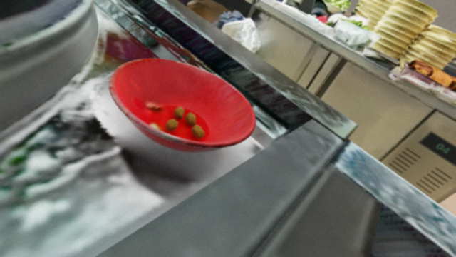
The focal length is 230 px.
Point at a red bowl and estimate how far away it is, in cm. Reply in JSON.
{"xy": [147, 79], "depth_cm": 26.2}
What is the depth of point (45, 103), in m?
0.21
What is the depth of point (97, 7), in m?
0.43
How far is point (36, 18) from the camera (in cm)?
20.2
